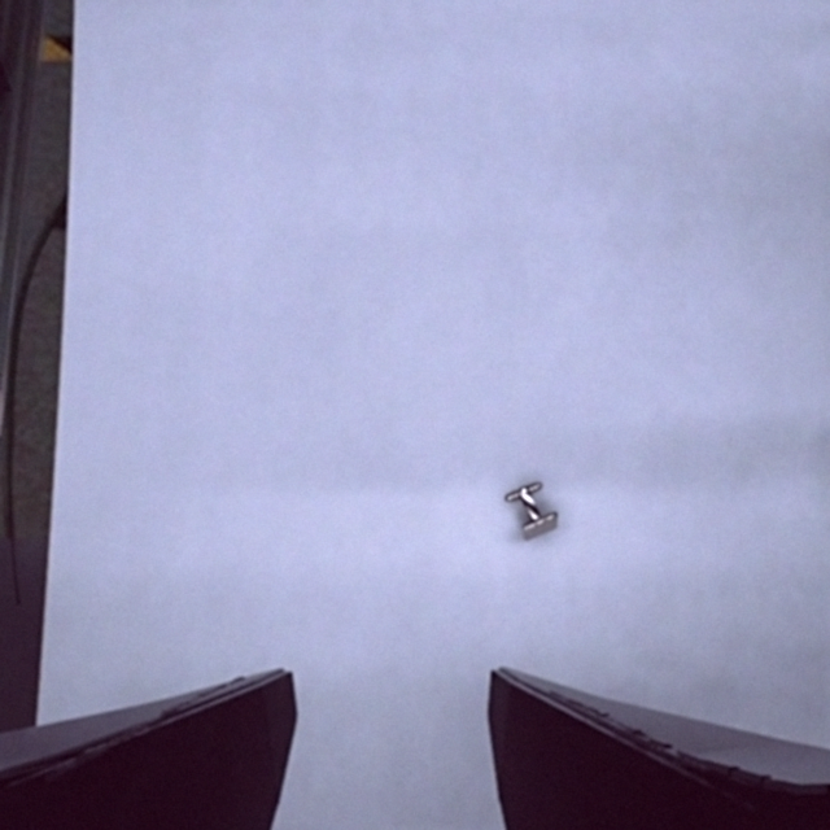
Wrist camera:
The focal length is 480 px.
Question: Please tell me the depth of the silver cufflink as seen from the camera.
Answer: around 197 mm

Question: In this image, is the point at (x=381, y=640) less than 90 mm from the tips of the fingers? Answer yes or no.
Answer: no

Question: Does aligning the hand with the point at (x=297, y=677) involve moving right? Answer yes or no.
Answer: no

Question: my fingertips and the point at (x=697, y=590): how far apart?
Answer: around 176 mm

Question: Need the vertical delta between the gripper's pointing axis and the point at (x=297, y=677) in end-effector coordinates.
Answer: 102 mm down

Question: Tell me how far into the scene the point at (x=297, y=677) sits, measured from the camera.
Answer: around 203 mm

Question: sideways offset the silver cufflink vs gripper
Answer: 56 mm to the right

